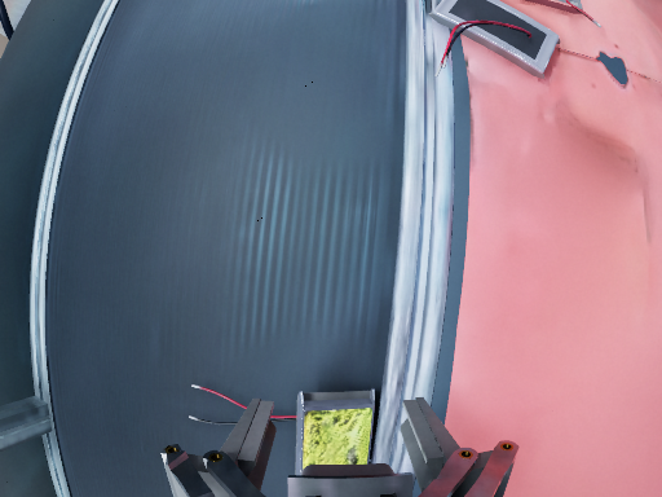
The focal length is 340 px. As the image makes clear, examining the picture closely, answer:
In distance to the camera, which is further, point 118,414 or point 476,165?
point 118,414

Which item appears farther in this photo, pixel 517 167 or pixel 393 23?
pixel 393 23

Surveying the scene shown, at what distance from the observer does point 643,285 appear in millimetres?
209

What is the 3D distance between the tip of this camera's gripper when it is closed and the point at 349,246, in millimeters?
122

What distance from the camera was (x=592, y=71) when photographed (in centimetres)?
22.6

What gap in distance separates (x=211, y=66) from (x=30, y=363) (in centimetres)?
44.2

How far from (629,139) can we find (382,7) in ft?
0.886

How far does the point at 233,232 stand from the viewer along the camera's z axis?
0.275 metres

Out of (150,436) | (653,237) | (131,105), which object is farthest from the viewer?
(131,105)

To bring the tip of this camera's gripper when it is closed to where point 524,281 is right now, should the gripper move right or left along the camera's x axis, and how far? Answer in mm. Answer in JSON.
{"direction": "right", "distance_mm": 144}

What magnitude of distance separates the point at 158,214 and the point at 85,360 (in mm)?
194

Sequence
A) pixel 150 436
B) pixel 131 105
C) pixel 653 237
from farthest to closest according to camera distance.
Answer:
pixel 131 105, pixel 150 436, pixel 653 237

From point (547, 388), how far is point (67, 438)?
54.5cm

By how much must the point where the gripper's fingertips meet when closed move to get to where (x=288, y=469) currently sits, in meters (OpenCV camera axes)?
(-0.041, 0.100, 0.068)

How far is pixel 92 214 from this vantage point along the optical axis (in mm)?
305

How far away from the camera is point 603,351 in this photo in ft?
0.697

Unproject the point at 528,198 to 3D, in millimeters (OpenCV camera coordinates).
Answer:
(155, -39, 233)

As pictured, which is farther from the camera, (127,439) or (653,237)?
(127,439)

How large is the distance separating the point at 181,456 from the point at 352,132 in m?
0.249

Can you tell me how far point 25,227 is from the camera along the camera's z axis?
32.3cm

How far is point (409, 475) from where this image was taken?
60mm

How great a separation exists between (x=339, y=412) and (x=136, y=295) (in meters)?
0.217

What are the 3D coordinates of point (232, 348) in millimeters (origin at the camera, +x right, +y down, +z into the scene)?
(-83, 85, 269)

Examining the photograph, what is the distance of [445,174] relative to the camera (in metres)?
0.246

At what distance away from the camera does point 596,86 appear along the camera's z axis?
0.740 ft

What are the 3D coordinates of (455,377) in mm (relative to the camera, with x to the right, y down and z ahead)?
(95, 98, 233)

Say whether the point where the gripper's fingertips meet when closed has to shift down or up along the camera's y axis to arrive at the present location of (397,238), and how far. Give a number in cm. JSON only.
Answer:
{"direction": "up", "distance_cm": 10.3}
